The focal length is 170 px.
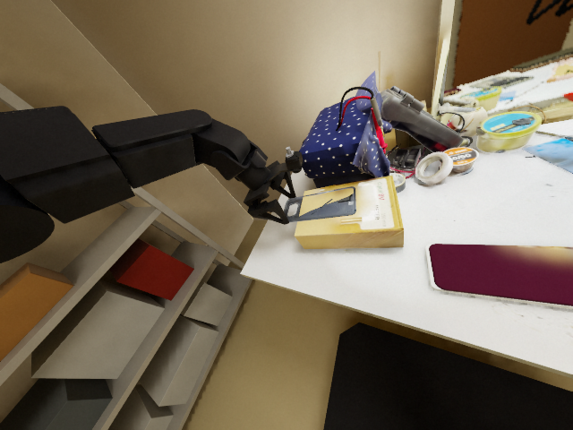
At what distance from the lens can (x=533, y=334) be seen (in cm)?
19.3

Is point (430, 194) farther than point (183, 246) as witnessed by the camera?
No

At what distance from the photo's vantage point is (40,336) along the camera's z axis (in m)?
0.509

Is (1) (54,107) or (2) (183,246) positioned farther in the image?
(2) (183,246)

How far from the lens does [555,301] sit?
0.631ft

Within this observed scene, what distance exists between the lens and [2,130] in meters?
0.172

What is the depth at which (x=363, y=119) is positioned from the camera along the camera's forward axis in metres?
0.357

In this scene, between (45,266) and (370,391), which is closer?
(370,391)

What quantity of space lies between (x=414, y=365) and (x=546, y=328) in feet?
1.612

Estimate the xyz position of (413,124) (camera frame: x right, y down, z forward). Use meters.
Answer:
(0.249, -0.177, 0.344)

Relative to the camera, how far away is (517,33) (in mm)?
309

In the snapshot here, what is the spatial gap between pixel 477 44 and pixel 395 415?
90.3cm

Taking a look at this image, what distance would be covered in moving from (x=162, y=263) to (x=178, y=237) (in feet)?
1.255

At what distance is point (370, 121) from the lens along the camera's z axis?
1.039 ft

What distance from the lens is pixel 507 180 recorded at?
30.2cm

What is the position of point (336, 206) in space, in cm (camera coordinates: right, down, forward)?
(10.2, -1.7, 35.9)

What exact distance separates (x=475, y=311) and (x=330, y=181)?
321mm
